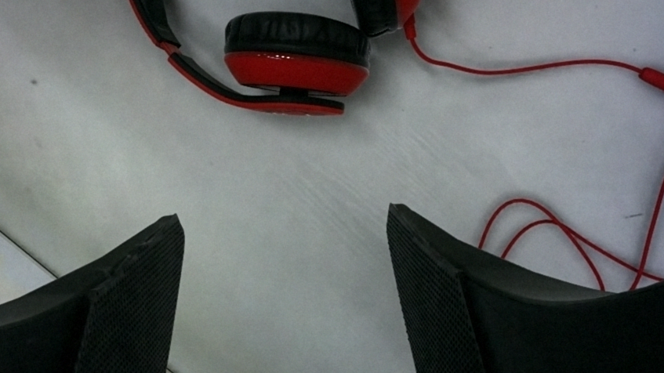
To line up with the red headphone cable at pixel 644,257, the gripper must shift right.
The estimated depth of the red headphone cable at pixel 644,257 from the camera is 34.4 cm.
The off-center distance of pixel 592,219 from the gripper centerline is 21.7 cm right.
